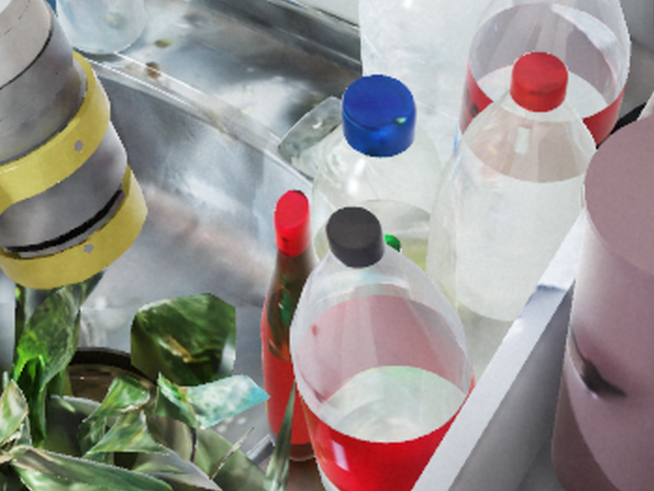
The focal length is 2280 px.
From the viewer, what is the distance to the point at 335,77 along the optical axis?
1721 mm

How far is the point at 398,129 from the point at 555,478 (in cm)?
28.0

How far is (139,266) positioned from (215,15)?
0.20 m

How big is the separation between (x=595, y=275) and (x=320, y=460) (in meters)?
0.27

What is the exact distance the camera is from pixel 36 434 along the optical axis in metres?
1.31

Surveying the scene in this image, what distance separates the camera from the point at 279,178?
1684mm

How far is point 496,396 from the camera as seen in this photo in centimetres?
118.2

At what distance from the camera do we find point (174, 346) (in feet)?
4.45

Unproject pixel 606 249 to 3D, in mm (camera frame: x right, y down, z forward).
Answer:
(133, 2, 1089)

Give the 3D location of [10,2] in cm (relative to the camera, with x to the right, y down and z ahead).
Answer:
(-13.2, -10.1, 95.4)

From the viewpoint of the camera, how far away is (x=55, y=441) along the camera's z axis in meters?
1.30

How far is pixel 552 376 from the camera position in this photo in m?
1.26

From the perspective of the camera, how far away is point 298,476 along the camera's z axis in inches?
59.50

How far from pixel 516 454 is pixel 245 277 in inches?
20.54
